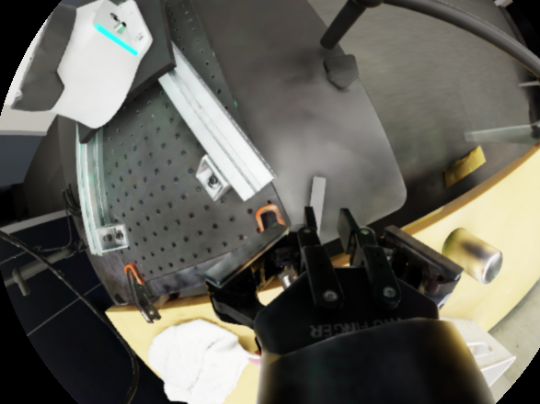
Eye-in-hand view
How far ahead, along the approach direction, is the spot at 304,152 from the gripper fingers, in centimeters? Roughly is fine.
approximately 9 cm
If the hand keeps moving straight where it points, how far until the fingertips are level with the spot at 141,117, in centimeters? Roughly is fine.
approximately 9 cm
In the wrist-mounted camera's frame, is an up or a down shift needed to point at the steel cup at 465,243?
down
